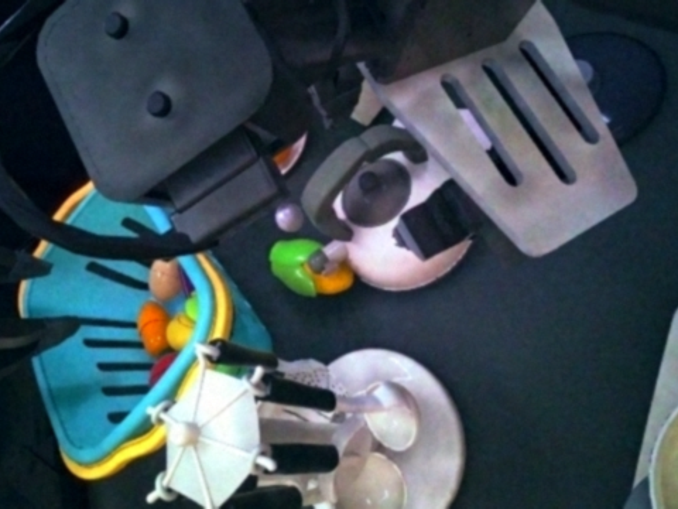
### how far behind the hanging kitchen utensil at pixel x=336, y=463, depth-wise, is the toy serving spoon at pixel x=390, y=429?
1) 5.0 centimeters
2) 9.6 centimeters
2

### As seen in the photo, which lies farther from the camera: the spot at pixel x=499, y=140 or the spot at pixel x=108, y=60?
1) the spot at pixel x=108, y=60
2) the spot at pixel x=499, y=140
2

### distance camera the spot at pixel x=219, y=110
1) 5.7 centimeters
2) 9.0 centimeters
2

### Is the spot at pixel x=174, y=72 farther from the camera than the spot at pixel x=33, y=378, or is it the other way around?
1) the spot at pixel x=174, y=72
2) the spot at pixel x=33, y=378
2

